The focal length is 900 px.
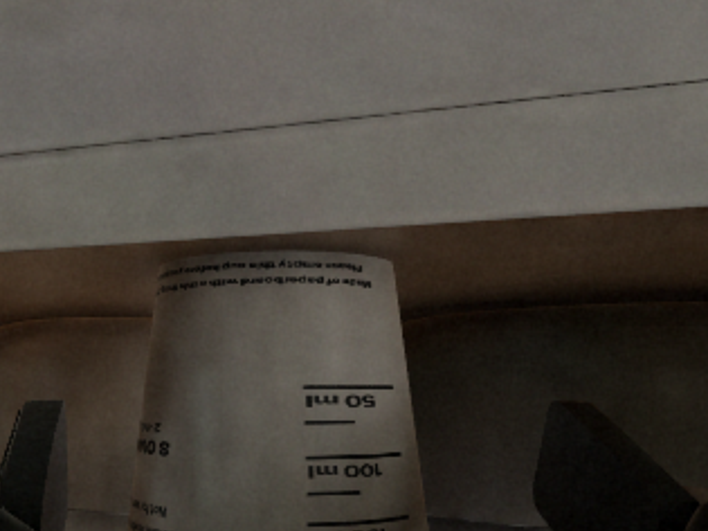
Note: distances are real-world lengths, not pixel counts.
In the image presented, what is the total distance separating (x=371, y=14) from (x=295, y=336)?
5.8 cm

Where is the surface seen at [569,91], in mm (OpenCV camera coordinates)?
(33, -27, 154)

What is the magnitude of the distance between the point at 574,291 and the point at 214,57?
5.91 inches

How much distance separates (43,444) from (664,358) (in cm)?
19.6

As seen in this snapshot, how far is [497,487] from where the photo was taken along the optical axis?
0.899 feet

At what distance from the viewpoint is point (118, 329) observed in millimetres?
322

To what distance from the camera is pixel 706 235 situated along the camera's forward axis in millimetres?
177

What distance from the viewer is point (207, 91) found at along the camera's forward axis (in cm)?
16.5

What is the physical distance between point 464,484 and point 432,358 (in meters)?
0.043

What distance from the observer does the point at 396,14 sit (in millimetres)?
161

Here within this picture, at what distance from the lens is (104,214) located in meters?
0.166

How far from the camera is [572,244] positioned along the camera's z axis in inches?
7.19

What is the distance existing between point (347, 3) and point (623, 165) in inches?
2.08

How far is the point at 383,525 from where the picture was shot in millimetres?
170

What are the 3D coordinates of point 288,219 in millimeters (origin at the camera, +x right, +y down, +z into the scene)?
(-12, -8, 160)

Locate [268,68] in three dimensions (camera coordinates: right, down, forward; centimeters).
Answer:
(-1.6, -3.4, 16.4)

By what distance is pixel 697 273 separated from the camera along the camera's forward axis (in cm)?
23.9

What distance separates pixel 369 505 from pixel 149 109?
0.084 m
